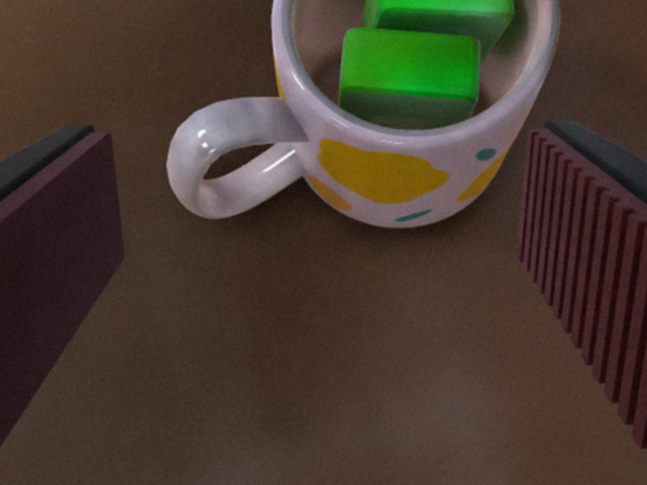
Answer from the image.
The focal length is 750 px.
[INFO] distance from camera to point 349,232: 13.2 inches
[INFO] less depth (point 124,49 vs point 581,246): Point 581,246
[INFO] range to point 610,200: 3.3 inches
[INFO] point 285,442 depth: 12.4 inches
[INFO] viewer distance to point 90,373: 12.7 inches
